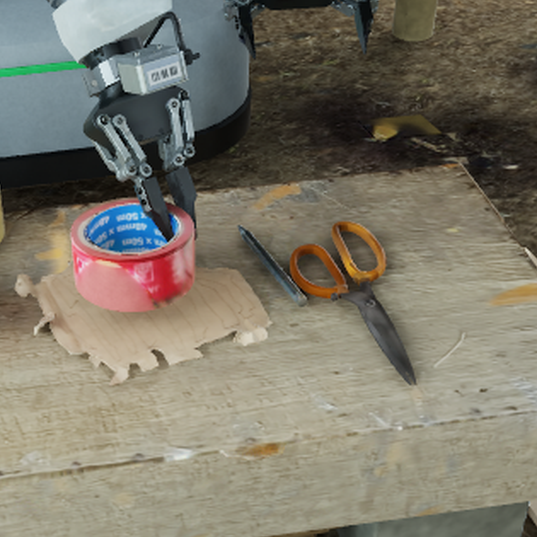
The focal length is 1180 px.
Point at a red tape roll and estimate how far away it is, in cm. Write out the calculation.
Position in the image: (144, 263)
Edges: (73, 254), (193, 254)
Size in pixels = 193 − 73 = 120 px
Physical size ≈ 9.8 cm
Depth = focal length × physical size ÷ size in pixels = 1180 × 9.8 ÷ 120 = 96.4 cm
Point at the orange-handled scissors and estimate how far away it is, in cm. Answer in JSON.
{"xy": [391, 346], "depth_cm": 94.7}
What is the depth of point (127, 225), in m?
1.013
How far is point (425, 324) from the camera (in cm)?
97.7
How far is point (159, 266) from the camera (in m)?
0.940
